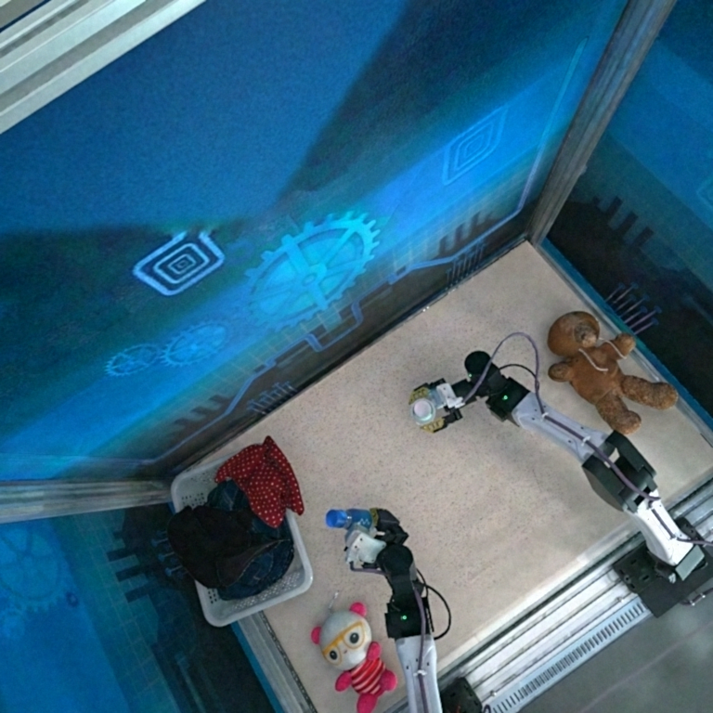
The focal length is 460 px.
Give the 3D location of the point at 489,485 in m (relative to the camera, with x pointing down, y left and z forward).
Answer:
(0.314, -0.326, 1.129)

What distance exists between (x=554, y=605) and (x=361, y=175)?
1021mm

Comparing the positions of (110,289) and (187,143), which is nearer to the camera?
(187,143)

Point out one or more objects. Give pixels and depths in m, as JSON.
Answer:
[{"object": "red skirt", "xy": [267, 469], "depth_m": 1.058}, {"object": "plush toy", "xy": [361, 664], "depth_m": 1.017}, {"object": "dark crumpled garment", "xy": [210, 550], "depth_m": 1.017}, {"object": "brown teddy bear", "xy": [580, 334], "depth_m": 1.087}]

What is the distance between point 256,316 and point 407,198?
31.9 cm

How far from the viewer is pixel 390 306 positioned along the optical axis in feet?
3.782

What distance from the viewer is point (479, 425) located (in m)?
1.165

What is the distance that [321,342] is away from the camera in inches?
42.01

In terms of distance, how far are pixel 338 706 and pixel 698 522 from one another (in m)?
0.926

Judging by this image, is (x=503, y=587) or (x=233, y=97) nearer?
(x=233, y=97)

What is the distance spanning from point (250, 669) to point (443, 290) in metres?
1.077

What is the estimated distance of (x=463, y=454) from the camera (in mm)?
1153

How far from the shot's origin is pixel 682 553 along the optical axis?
891mm

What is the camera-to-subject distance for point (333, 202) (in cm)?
64.9

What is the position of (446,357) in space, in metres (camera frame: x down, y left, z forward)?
(0.004, -0.236, 1.217)

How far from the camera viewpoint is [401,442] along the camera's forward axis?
117.9cm

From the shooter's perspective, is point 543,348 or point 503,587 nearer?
point 503,587

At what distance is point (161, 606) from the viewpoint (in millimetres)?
955
